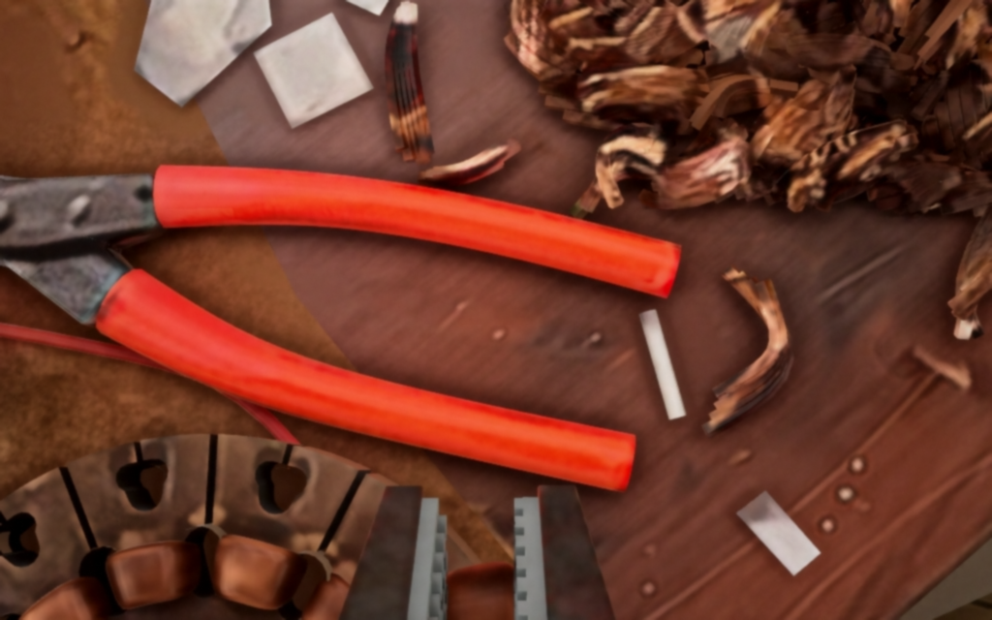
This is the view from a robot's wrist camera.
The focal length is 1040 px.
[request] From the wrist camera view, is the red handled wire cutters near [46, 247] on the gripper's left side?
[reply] Yes
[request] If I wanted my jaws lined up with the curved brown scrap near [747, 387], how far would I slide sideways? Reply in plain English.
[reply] 52 mm to the right, approximately.
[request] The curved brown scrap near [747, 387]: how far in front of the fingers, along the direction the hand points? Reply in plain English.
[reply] The curved brown scrap near [747, 387] is 76 mm ahead.
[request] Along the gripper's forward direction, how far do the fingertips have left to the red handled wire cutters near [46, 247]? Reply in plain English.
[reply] About 88 mm along the axis.
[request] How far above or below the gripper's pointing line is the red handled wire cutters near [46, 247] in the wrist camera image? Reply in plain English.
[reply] Approximately 16 mm up.
